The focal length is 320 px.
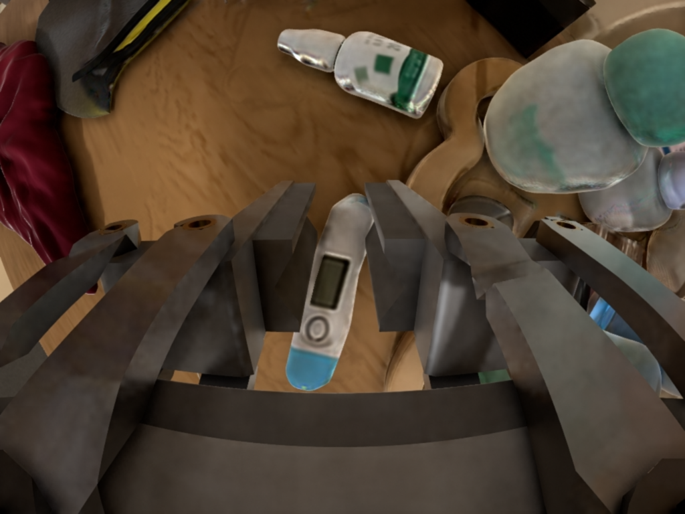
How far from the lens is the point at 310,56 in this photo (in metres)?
0.12

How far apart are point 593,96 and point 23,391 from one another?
0.13 meters

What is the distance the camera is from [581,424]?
13 mm

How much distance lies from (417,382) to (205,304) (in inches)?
4.97

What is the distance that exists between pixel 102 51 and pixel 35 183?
0.09 meters

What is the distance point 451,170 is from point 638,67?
0.09 metres

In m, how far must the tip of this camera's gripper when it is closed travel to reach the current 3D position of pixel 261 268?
0.06

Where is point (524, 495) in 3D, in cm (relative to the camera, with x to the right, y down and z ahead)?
(1.1, 1.5, 1.3)

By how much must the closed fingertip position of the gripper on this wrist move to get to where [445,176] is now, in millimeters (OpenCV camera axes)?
(47, -21, 25)

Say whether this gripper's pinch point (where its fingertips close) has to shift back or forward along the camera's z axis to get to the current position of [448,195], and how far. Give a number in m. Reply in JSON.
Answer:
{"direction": "forward", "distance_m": 0.038}

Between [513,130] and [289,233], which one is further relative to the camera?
[513,130]

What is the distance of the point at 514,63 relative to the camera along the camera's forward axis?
0.13 m

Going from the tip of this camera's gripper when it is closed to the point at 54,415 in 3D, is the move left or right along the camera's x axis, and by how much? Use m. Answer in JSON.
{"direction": "left", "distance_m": 0.018}

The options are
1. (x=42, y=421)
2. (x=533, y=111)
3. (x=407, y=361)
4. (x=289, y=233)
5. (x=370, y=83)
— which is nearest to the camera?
(x=42, y=421)

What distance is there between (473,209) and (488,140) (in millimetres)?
34

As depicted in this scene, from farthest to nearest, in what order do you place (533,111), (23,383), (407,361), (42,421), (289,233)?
(23,383), (407,361), (533,111), (289,233), (42,421)

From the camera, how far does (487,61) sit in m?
0.13

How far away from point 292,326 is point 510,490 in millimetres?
55

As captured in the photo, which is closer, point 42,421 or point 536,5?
point 42,421

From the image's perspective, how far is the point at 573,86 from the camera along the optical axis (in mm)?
71

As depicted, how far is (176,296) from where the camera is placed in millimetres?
29

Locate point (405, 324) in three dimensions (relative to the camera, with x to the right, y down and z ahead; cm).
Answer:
(1.3, 1.4, 6.5)

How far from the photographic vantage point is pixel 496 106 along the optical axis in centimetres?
11.8

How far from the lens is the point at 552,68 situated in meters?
0.08

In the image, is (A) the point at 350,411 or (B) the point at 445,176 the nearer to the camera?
(A) the point at 350,411

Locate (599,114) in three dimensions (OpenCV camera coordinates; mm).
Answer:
(78, -43, 67)

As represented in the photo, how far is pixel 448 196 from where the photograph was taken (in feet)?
0.49
